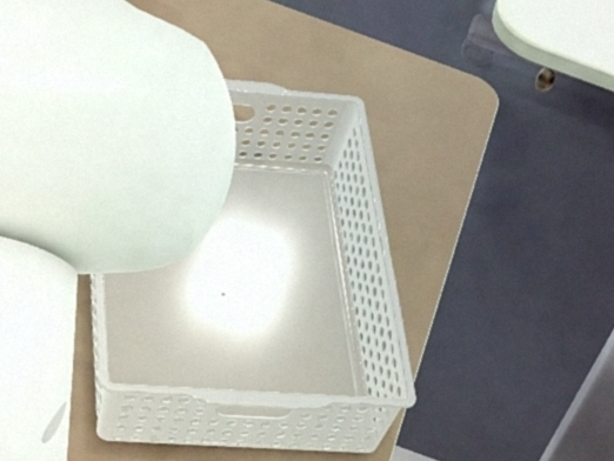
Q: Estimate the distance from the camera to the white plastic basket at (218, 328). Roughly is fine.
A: 140 centimeters
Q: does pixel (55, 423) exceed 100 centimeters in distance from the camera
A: no
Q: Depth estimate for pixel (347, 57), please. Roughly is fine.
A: 163 centimeters
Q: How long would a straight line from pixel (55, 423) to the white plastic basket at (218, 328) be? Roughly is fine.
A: 66 centimeters
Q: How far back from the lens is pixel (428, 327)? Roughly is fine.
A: 145 centimeters
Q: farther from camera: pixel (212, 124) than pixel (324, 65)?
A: no
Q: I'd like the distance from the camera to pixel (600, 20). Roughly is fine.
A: 175 centimeters
